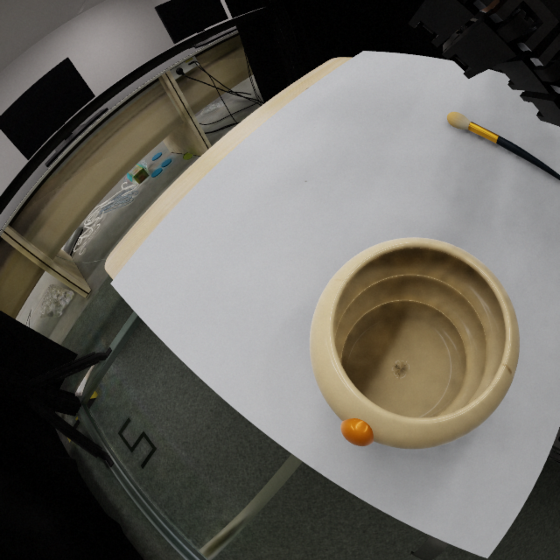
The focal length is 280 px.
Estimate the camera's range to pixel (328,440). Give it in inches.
7.0 in
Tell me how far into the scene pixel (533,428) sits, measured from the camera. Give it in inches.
4.9 in
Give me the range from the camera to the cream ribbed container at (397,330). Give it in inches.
7.9 in
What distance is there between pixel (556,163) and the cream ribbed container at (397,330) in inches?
13.8 in
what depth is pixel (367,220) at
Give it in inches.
10.4 in
